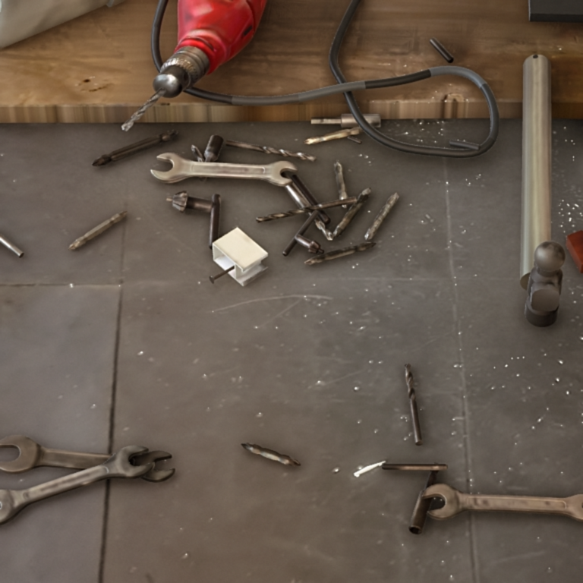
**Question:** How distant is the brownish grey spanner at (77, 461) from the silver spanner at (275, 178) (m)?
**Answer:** about 0.36 m

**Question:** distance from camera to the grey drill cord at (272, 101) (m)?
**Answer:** about 2.02 m

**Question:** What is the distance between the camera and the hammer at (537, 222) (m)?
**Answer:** about 1.89 m

